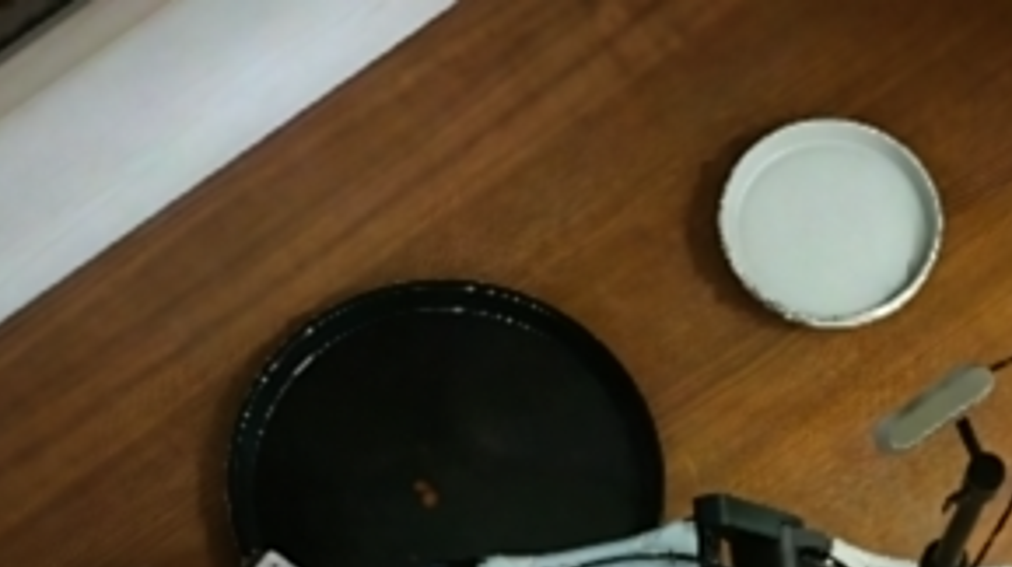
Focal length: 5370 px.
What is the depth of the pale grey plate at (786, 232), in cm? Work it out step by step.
Physical size ≈ 17.9 cm
Opposite edges: (756, 145), (905, 293)
Size in pixels = √((905 - 756)² + (293 - 145)²) = 210 px
Depth = focal length × physical size / size in pixels = 5370 × 17.9 / 210 = 457.7 cm
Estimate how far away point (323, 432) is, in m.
4.439
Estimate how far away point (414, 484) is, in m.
4.433
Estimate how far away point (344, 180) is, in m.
4.513
